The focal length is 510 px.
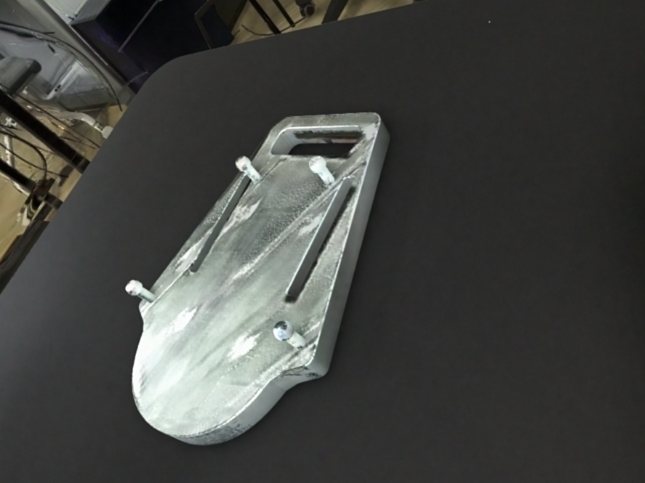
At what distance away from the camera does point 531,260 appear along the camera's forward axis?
0.292 metres

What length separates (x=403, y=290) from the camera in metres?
0.323

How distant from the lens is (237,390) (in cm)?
31.8

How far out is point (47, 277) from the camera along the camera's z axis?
1.858 feet

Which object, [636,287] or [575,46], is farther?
[575,46]

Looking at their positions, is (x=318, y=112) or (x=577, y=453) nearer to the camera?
(x=577, y=453)

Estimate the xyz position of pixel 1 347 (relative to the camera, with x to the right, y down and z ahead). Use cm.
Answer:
(-34.2, 11.3, 53.3)

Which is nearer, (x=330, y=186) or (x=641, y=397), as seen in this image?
(x=641, y=397)

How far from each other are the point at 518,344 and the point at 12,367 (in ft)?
1.581

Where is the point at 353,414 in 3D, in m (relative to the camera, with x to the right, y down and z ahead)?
(0.018, 0.102, 0.292)

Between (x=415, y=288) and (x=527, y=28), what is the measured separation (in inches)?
9.25

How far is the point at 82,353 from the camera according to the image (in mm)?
456

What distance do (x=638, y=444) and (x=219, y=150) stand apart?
17.30 inches

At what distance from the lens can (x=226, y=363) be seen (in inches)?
13.19

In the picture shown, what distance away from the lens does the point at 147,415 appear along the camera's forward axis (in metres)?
0.344

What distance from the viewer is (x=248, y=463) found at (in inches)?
12.13

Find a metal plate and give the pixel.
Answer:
(261,302)

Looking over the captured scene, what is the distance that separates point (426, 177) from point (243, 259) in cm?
14.9
